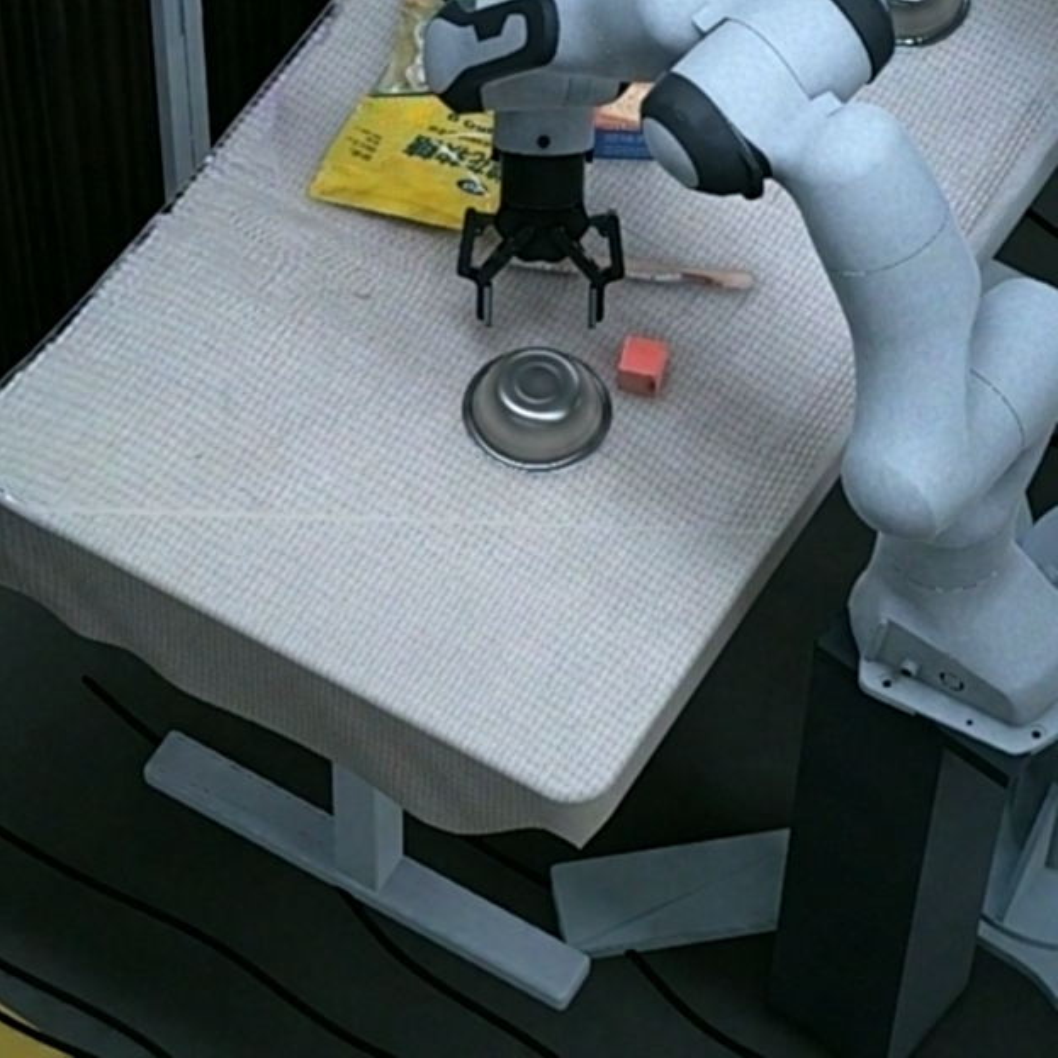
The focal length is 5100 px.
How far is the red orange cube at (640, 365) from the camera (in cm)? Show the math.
Physical size ≈ 5.0 cm
Opposite edges: (634, 393), (647, 340)
Size in the image = √((647 − 634)² + (393 − 340)²) = 55 px
Depth = focal length × physical size / size in the image = 5100 × 5.0 / 55 = 463.6 cm
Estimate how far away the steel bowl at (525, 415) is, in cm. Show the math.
Physical size ≈ 13.3 cm
Opposite edges: (462, 410), (612, 410)
Size in the image = 612 − 462 = 150 px
Depth = focal length × physical size / size in the image = 5100 × 13.3 / 150 = 452.2 cm
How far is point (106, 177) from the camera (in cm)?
510.4
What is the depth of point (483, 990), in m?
4.999
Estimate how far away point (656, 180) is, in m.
4.640
